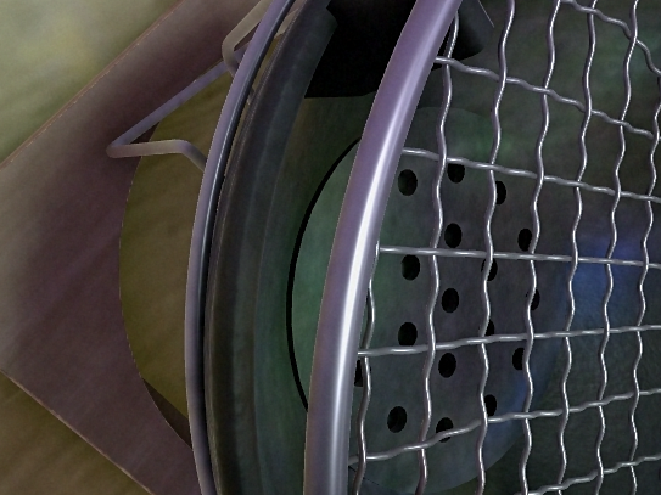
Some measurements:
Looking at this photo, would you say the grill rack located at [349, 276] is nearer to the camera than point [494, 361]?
Yes
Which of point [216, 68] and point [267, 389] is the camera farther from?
point [216, 68]
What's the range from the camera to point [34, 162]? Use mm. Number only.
224
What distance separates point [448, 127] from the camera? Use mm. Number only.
240
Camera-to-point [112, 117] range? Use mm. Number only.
239
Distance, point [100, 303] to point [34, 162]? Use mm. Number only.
48
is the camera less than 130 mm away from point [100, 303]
No
